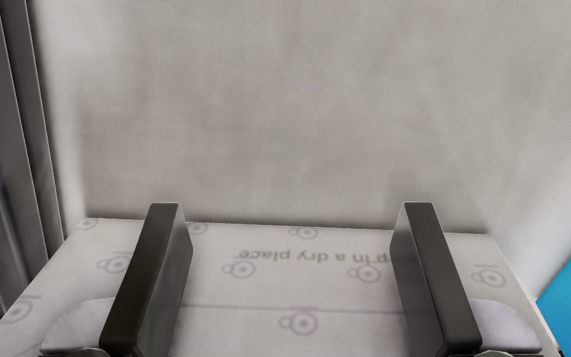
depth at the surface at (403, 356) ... 9 centimetres
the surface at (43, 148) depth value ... 11 centimetres
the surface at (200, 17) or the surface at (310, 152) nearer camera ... the surface at (200, 17)
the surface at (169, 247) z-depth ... 9 centimetres
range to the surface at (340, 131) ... 11 centimetres
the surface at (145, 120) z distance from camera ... 11 centimetres
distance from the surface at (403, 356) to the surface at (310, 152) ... 6 centimetres
